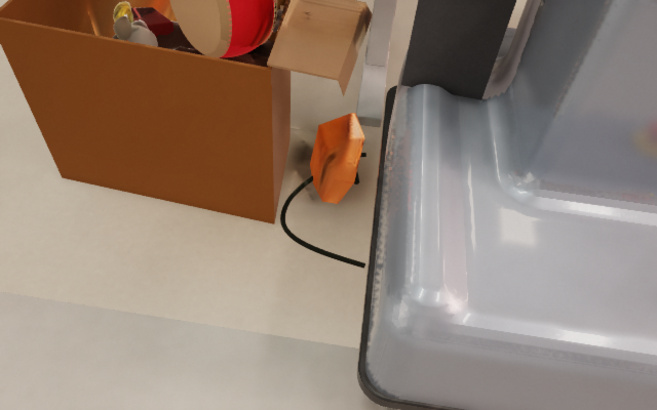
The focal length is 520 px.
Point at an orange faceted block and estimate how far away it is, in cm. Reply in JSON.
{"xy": [348, 135], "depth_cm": 110.0}
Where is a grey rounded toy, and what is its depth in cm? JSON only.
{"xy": [123, 32], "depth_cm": 94.0}
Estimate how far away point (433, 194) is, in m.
0.710
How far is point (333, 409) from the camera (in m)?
0.862
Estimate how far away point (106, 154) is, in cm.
107.1
